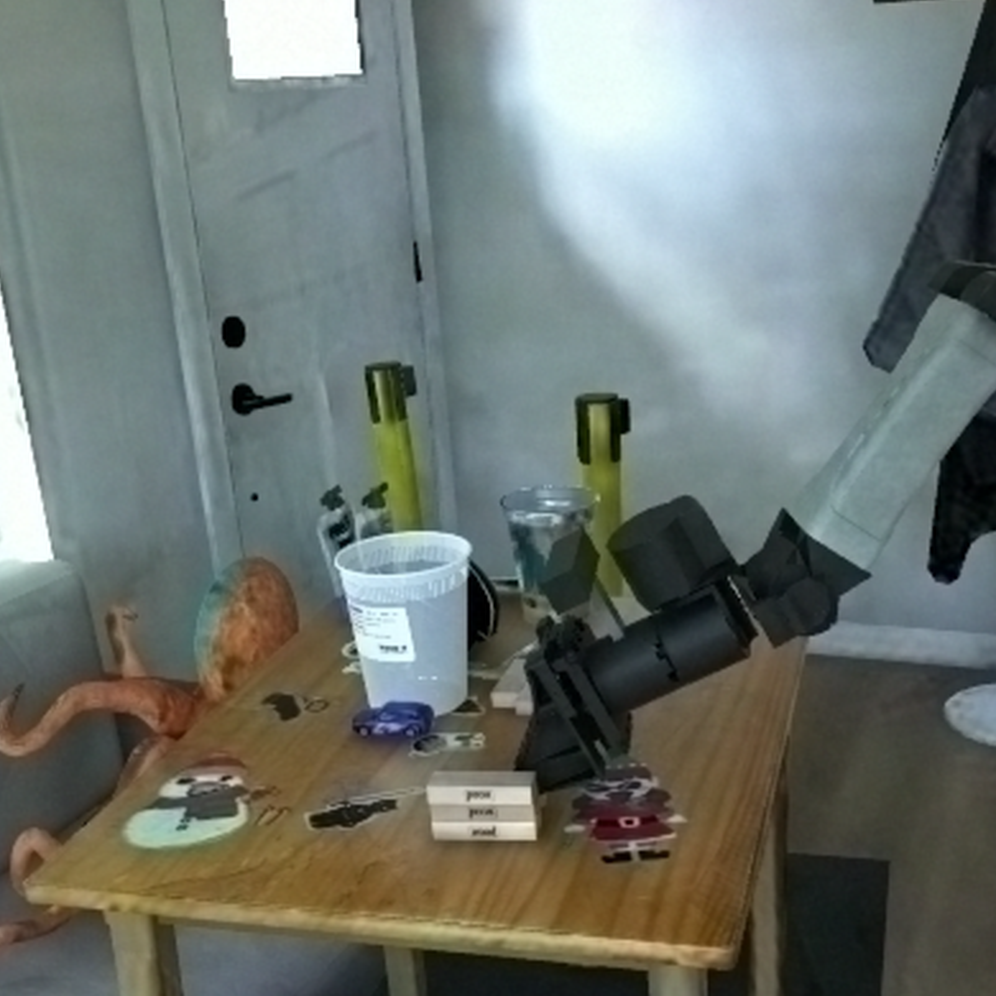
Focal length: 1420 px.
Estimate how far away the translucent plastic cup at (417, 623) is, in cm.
119.6
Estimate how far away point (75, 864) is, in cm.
102.2
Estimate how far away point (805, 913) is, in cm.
185.1
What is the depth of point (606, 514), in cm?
223.2
